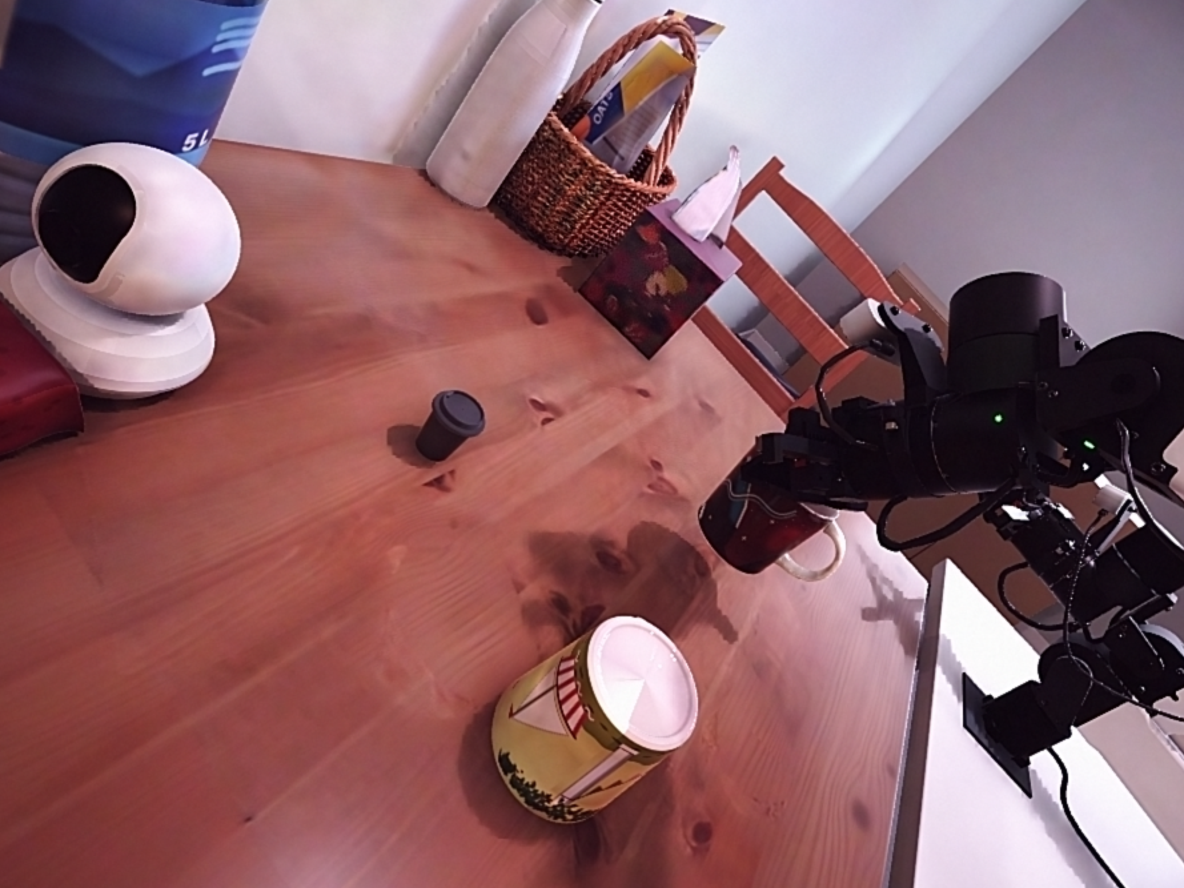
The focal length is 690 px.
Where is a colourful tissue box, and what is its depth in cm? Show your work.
Location: (675, 248)
Edge pixels: (610, 323), (742, 185)
Apparent size = √((742 - 610)² + (323 - 185)²) = 191 px
Actual size ≈ 21.0 cm
Distance = focal length × actual size / apparent size = 690 × 21.0 / 191 = 75.9 cm
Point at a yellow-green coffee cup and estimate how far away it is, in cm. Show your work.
Location: (557, 751)
Edge pixels: (506, 783), (680, 653)
Apparent size = √((680 - 506)² + (783 - 653)²) = 217 px
Actual size ≈ 10.7 cm
Distance = focal length × actual size / apparent size = 690 × 10.7 / 217 = 34.0 cm
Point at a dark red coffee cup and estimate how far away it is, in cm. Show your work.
Location: (767, 525)
Edge pixels: (718, 486), (830, 574)
Apparent size = √((830 - 718)² + (574 - 486)²) = 142 px
Actual size ≈ 10.6 cm
Distance = focal length × actual size / apparent size = 690 × 10.6 / 142 = 51.5 cm
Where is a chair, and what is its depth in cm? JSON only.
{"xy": [833, 241], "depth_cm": 132.7}
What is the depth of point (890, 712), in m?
0.637
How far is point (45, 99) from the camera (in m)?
0.288
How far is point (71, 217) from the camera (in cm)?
27.9
